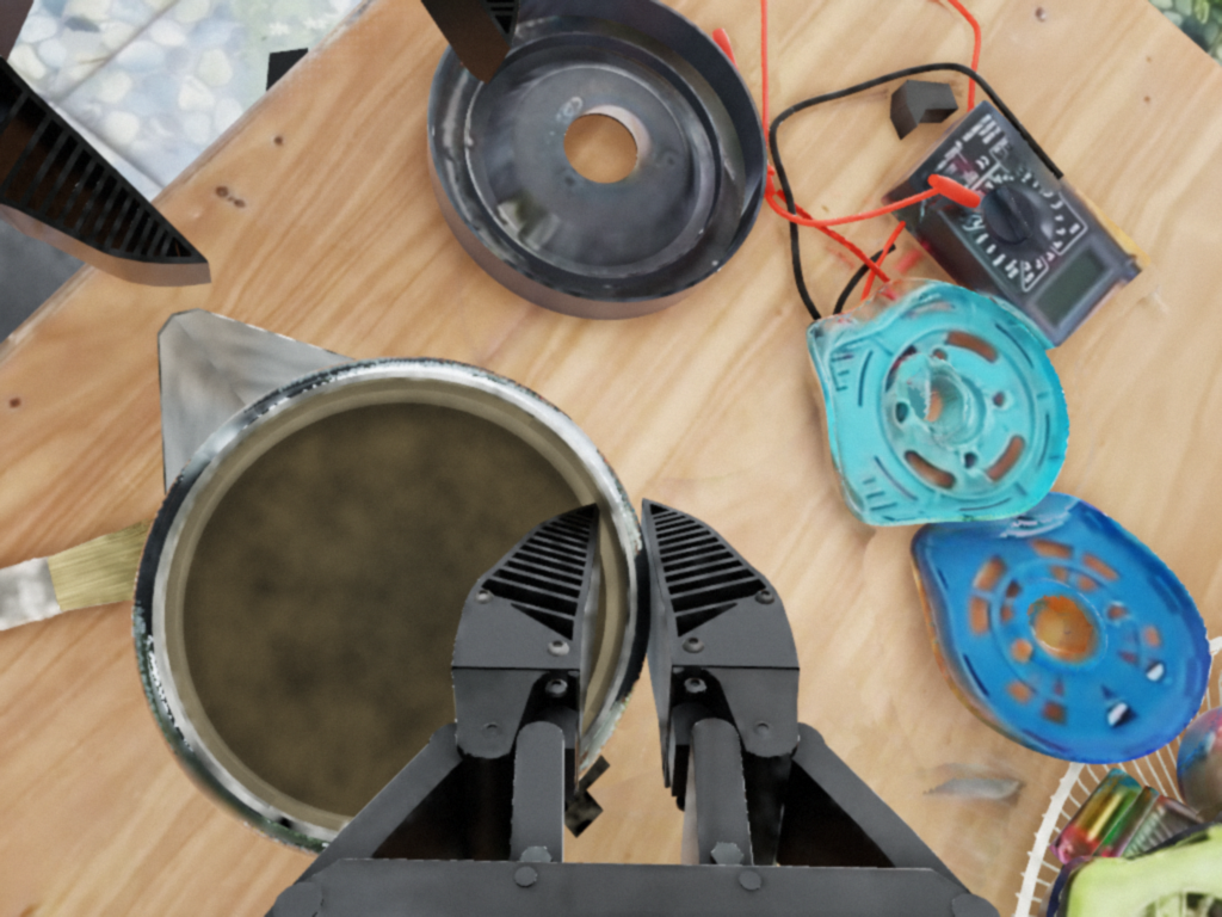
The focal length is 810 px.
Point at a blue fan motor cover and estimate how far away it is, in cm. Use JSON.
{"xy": [1018, 590], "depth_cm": 37.7}
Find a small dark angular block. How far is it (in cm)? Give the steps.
Location: (908, 115)
Edge pixels: (890, 116), (951, 89)
Apparent size = sqrt((951 - 890)^2 + (116 - 89)^2) = 67 px
Real size ≈ 3.4 cm
Depth = focal length * real size / apparent size = 810 * 3.4 / 67 = 41.1 cm
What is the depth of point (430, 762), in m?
0.122
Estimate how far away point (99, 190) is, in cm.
17.5
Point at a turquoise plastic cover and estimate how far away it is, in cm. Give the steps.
Location: (979, 392)
Edge pixels: (915, 277), (968, 521)
Apparent size = sqrt((968 - 915)^2 + (521 - 277)^2) = 250 px
Real size ≈ 11.8 cm
Depth = focal length * real size / apparent size = 810 * 11.8 / 250 = 38.2 cm
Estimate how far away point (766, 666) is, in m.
0.139
